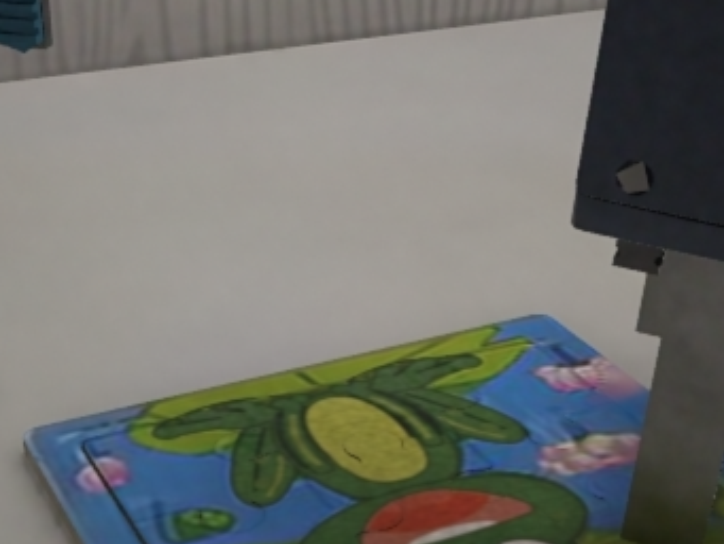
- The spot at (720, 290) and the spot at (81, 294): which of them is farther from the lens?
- The spot at (81, 294).
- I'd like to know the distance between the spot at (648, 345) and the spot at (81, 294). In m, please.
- 0.165 m.
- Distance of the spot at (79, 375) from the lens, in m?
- 0.457 m.
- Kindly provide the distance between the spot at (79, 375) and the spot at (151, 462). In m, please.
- 0.061 m.
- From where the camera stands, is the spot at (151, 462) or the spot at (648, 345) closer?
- The spot at (151, 462).
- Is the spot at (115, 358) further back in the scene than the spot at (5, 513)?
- Yes.
